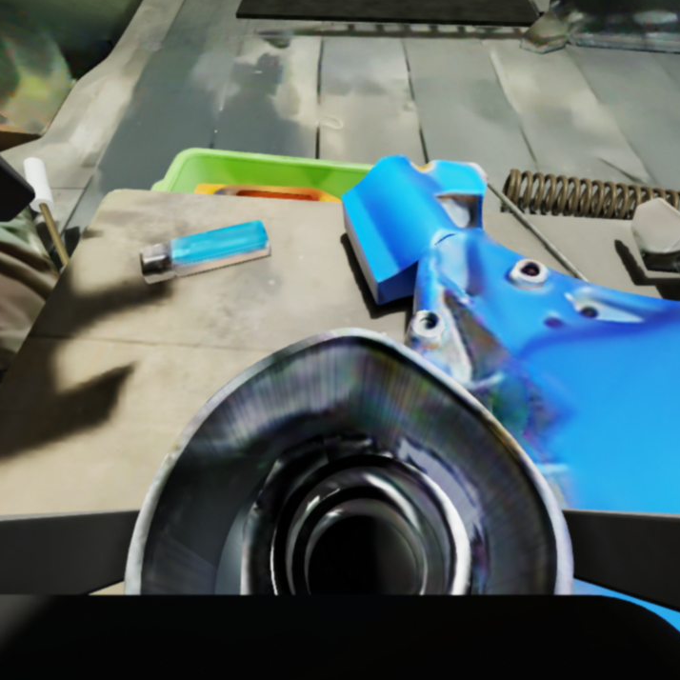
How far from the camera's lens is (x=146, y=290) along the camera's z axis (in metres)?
0.254

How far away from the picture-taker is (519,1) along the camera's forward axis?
3.409 feet

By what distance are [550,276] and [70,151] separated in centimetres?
78.8

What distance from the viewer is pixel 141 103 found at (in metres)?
0.777

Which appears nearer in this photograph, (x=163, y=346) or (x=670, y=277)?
(x=163, y=346)

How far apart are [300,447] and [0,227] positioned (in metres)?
0.441

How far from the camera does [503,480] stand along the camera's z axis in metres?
0.077

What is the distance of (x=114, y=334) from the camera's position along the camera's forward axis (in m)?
0.236

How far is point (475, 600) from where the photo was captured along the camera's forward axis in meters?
0.020

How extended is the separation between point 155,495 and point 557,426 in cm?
10.7

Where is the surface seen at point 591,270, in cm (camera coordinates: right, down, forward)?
(15.5, -4.3, 26.7)

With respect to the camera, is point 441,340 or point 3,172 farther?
point 441,340

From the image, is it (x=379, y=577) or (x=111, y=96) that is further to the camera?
(x=111, y=96)

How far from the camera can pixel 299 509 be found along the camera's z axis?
0.271ft

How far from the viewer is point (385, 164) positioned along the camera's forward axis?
23.9cm

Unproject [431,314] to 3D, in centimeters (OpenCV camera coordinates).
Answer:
(3.4, -0.9, 15.9)

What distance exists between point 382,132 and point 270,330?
61.2 cm
